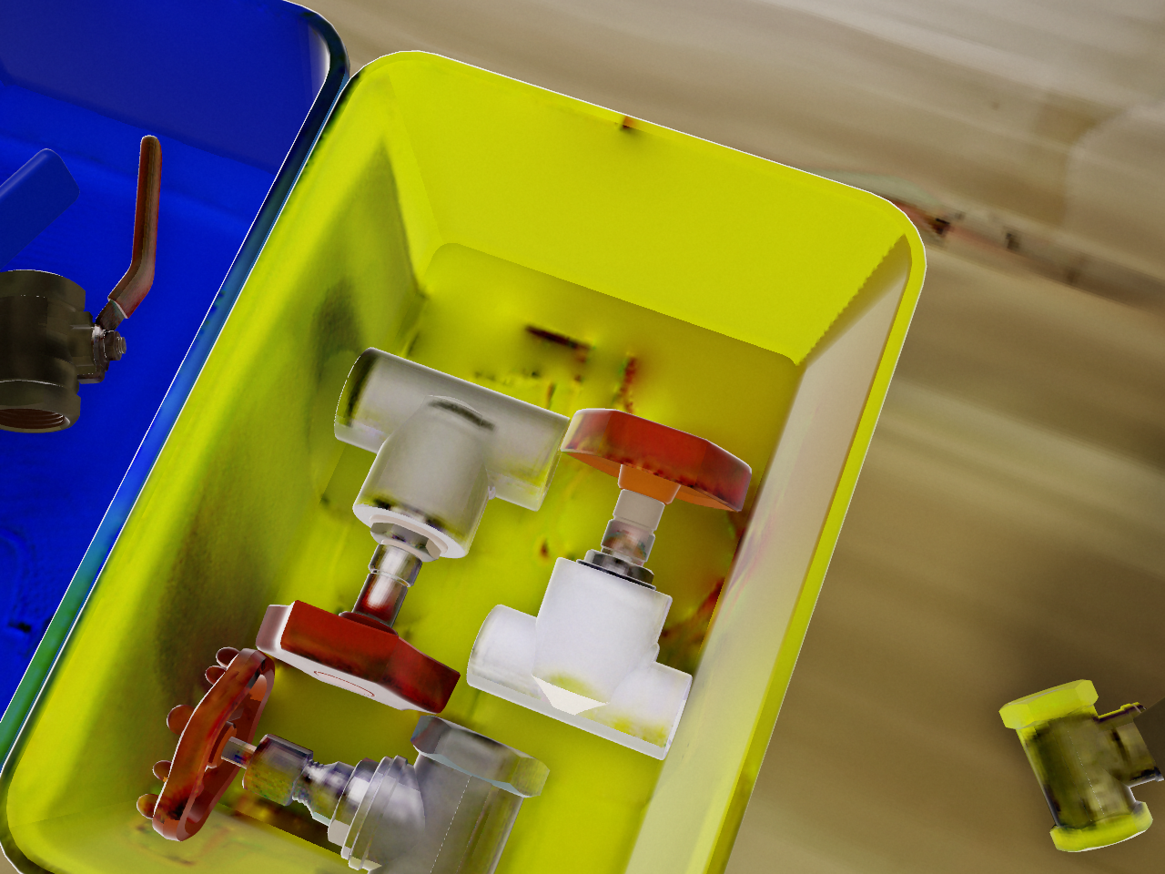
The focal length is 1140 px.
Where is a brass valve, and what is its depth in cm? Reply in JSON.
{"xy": [1060, 726], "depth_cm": 33.7}
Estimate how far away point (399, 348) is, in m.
0.402
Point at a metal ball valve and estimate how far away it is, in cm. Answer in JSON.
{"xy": [45, 182], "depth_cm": 28.4}
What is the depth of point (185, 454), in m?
0.318
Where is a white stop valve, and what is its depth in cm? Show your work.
Location: (555, 672)
Edges: (561, 721), (675, 428)
Size in the image = √((675 − 561)² + (721 − 428)²) = 314 px
Actual size ≈ 9.4 cm
Depth = focal length × actual size ÷ size in the image = 1140 × 9.4 ÷ 314 = 34.1 cm
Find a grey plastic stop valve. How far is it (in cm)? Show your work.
Location: (397, 405)
Edges: (355, 692), (466, 380)
Size in the image = √((466 − 355)² + (692 − 380)²) = 331 px
Actual size ≈ 10.3 cm
Depth = focal length × actual size ÷ size in the image = 1140 × 10.3 ÷ 331 = 35.5 cm
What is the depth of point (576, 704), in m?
0.337
